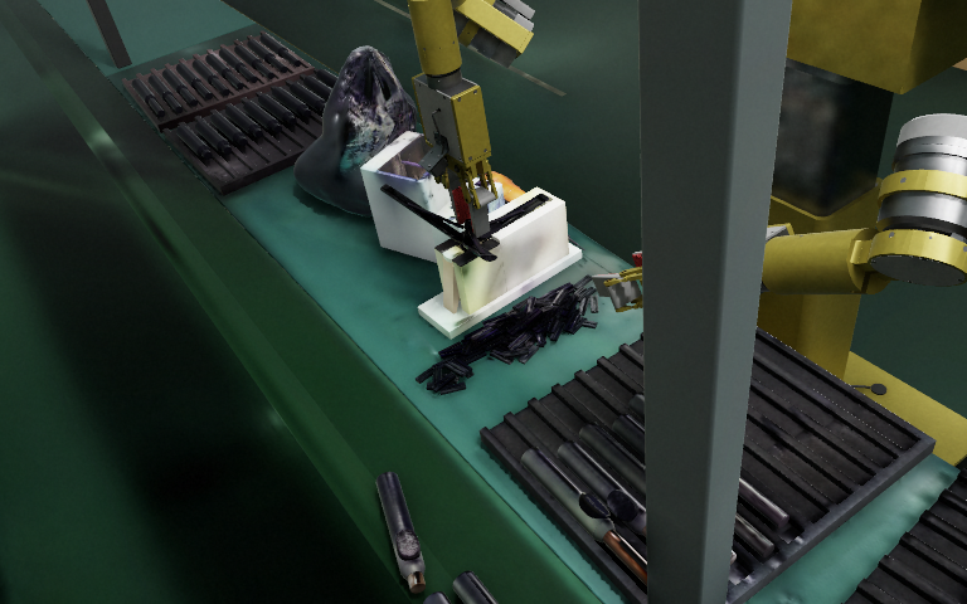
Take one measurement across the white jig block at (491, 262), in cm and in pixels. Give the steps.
Physical size ≈ 25.0 cm
Endpoints: (418, 308), (566, 216)
Apparent size = √((566 - 418)² + (308 - 216)²) = 174 px
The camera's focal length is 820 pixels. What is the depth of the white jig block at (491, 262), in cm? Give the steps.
Depth = focal length · physical size / apparent size = 820 · 25.0 / 174 = 117.8 cm
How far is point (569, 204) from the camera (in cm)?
266.8
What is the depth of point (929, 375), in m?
1.922
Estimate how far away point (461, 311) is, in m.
1.150
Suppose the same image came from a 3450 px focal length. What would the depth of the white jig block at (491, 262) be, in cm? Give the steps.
Depth = focal length · physical size / apparent size = 3450 · 25.0 / 174 = 495.7 cm
